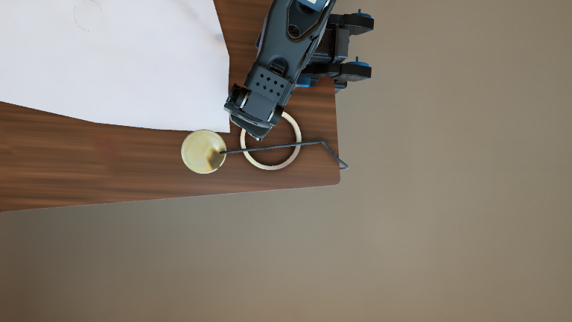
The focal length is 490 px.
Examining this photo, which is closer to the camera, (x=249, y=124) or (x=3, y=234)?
(x=249, y=124)

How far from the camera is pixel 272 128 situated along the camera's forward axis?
744 mm

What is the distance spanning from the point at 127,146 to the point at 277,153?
0.22 m

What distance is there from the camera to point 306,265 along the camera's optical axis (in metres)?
1.51

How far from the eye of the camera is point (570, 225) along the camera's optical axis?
165.9cm

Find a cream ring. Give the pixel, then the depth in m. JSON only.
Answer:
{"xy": [272, 168], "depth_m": 0.732}

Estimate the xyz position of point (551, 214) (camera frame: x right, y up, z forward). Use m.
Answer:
(0.895, -0.180, 1.647)

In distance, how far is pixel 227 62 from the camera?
73.2cm

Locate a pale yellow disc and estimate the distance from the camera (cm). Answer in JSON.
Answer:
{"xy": [208, 148], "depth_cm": 72.3}

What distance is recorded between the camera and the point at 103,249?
4.657ft

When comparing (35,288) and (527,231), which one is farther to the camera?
(527,231)

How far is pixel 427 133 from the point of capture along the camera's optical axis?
5.185ft

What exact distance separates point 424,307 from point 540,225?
0.49 meters

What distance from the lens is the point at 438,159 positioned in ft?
5.20

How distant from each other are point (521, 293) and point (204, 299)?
104.2 cm

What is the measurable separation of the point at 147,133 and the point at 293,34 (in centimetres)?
25.6

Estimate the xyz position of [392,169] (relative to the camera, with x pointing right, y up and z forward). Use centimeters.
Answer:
(34.1, -2.7, 156.1)

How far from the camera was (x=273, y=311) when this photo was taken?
149.6cm

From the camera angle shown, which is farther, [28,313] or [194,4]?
[28,313]

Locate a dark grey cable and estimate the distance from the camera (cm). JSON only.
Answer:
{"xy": [313, 142], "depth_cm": 74.0}
